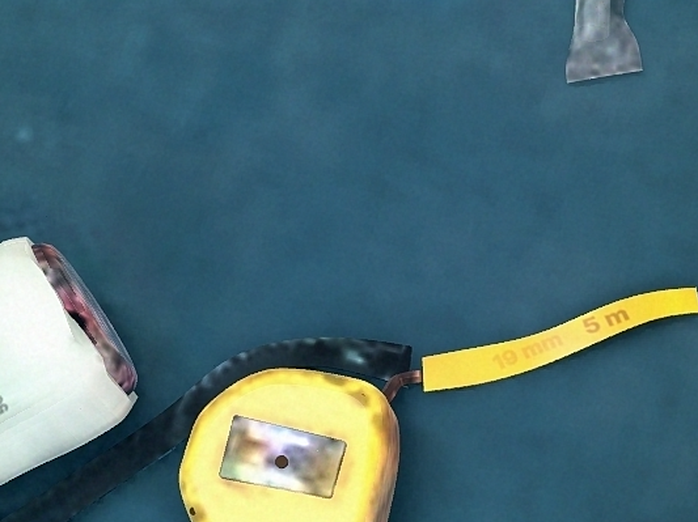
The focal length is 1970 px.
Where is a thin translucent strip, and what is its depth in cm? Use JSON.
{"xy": [604, 56], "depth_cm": 62.9}
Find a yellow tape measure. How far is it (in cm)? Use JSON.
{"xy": [299, 440], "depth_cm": 56.8}
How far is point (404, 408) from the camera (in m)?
0.60
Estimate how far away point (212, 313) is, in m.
0.62
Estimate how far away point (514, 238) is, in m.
0.62
